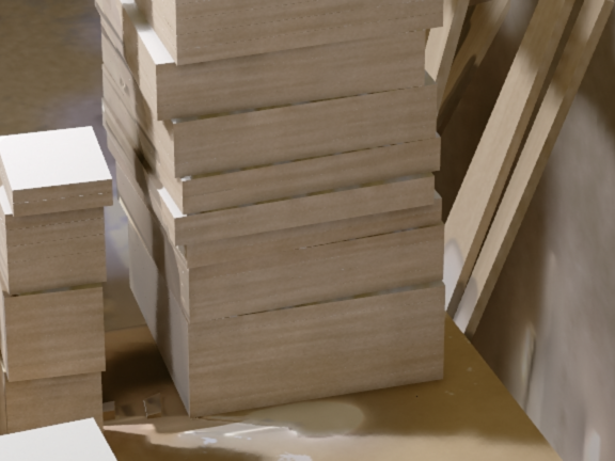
Input: Let me know whether the stacked slab near (28, 251) is farther from the camera than 13 ft.
Output: no
Input: distance from camera to pixel (594, 5) in feet? Reply in plain English.
Output: I'd estimate 12.8 ft.
Input: What's the camera depth reading for pixel (111, 69) in feet? Reply in plain English.
Output: Its depth is about 11.2 ft.
